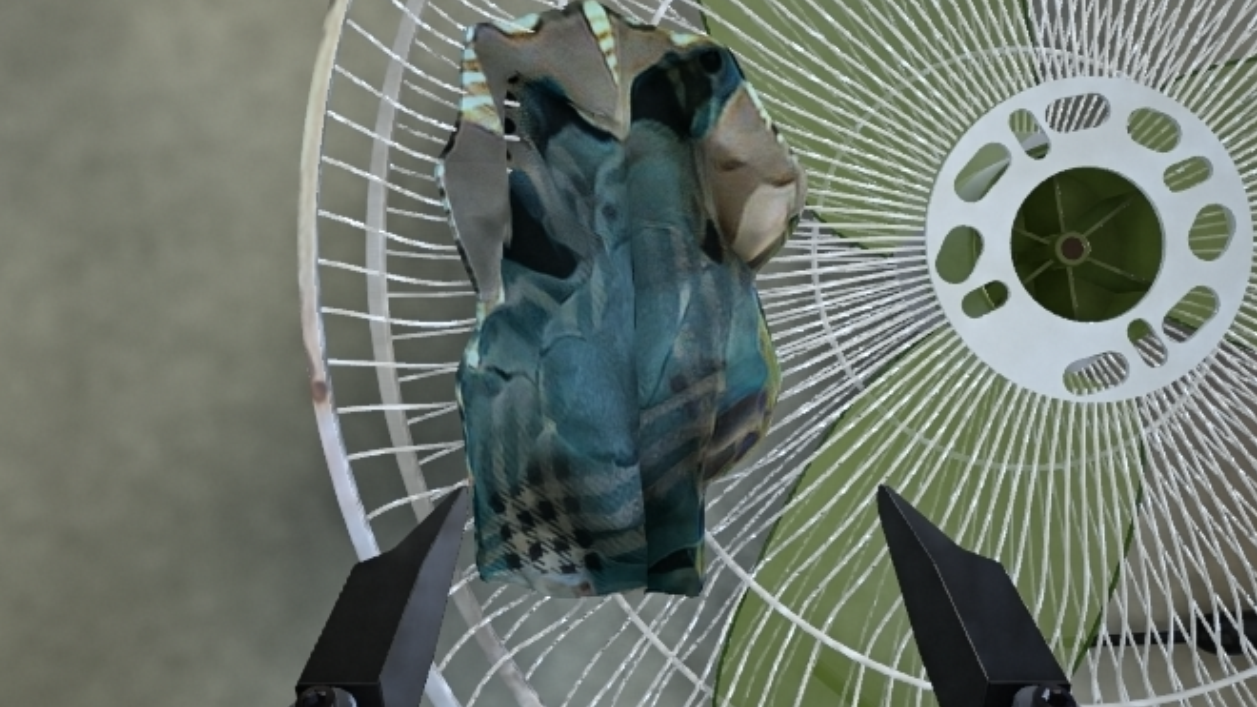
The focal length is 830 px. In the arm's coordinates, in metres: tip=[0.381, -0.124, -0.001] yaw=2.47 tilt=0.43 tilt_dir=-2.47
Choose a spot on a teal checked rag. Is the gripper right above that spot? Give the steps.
Teal checked rag: pixel (570, 399)
Going straight down, the gripper lands at: (653, 446)
Gap right in the image ≈ -0.023 m
Gap up in the image ≈ 0.013 m
Image right, in the arm's axes = (cos(yaw), sin(yaw)) = (cos(2.47), sin(2.47)) = (-0.783, 0.622)
Image up, in the arm's axes = (-sin(yaw), cos(yaw)) = (-0.622, -0.783)
Move = gap right × image right + gap up × image up = -0.023 × (-0.783, 0.622) + 0.013 × (-0.622, -0.783) = (0.010, -0.024) m
Goal = tip + move = (0.381, -0.124) + (0.010, -0.024) = (0.391, -0.148) m
Distance to move = √(0.010² + (-0.024)²) = 0.026 m
Lined up (within 0.02 m)? 0.026 ≥ 0.02, so no
